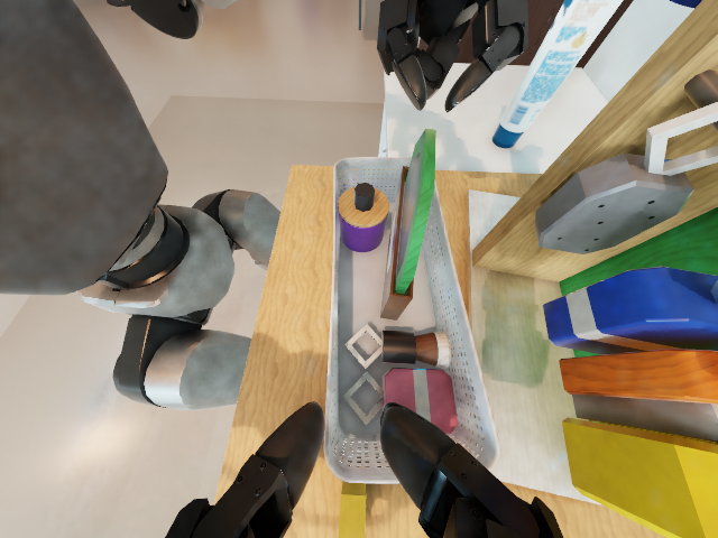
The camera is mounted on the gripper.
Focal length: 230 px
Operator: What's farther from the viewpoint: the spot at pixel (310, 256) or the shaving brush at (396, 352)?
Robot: Looks like the spot at pixel (310, 256).
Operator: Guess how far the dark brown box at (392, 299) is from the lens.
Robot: I'd estimate 16.2 centimeters.
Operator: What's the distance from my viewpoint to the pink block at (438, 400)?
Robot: Maybe 16.6 centimeters.
